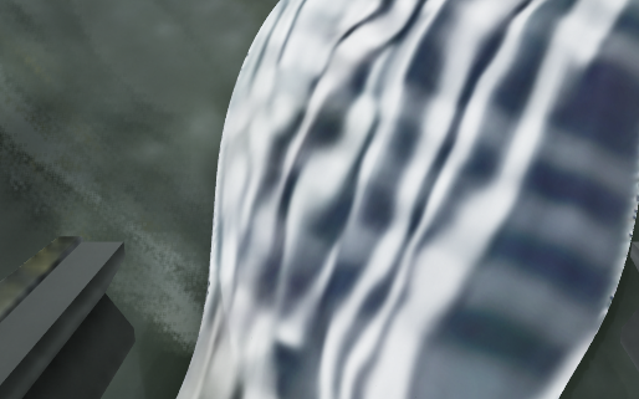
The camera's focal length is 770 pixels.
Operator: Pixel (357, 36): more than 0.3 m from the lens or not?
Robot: nope
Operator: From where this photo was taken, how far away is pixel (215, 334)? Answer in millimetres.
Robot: approx. 160 mm
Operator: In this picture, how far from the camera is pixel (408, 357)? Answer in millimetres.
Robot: approx. 140 mm
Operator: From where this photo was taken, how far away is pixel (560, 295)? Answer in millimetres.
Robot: approx. 143 mm
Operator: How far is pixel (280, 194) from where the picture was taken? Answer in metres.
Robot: approx. 0.168 m
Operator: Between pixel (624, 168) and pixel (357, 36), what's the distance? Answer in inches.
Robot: approx. 2.7 in
